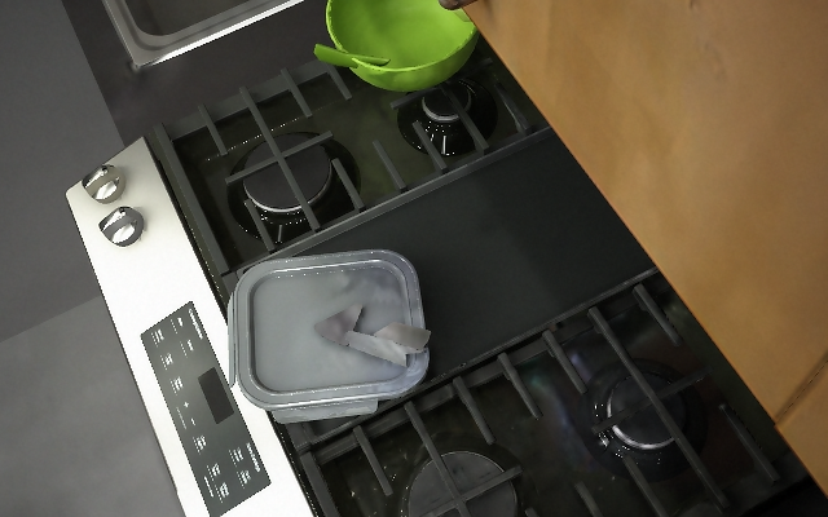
Q: For my lab report, what is the width of the stove knob at (96,184)?
A) 0.014 m B) 0.007 m C) 0.050 m D) 0.026 m
A: C
Q: Can you tell me which is farther away, the stove knob at (96,184) or the stove grate at (757,481)?
A) the stove knob B) the stove grate
A: A
